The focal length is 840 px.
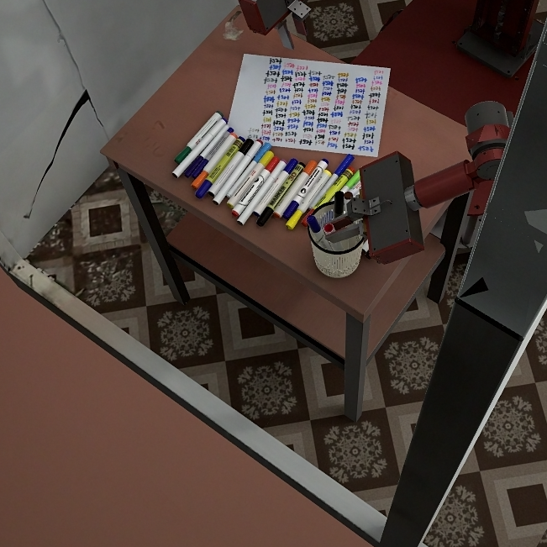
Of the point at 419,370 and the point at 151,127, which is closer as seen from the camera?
the point at 151,127

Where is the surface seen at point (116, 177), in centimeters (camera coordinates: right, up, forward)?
(-46.9, 28.6, 251.0)

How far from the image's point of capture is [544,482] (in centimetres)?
206.6

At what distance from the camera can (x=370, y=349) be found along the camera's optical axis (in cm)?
188.2

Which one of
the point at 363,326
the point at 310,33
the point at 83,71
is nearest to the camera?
the point at 363,326

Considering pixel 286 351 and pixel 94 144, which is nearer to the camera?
pixel 286 351

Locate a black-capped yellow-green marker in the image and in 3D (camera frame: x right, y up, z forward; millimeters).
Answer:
[291, 181], at (33, 170, 1561)

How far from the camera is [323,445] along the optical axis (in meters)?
2.131

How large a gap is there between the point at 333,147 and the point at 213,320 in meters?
0.833

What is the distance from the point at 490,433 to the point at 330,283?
865 millimetres

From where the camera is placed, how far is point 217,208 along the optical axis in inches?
61.68

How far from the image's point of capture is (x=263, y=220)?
5.023ft

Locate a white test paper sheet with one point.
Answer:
(284, 87)

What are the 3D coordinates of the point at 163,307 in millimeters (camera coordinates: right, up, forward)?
(-303, -95, 2322)

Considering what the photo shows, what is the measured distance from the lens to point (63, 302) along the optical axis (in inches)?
90.61

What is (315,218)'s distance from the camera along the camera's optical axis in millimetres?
1384

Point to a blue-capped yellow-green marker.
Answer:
(234, 146)

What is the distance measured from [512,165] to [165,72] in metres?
2.155

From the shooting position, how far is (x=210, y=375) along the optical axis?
2231 millimetres

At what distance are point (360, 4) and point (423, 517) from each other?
182.9cm

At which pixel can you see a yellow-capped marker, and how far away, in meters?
(294, 220), 1.528 meters
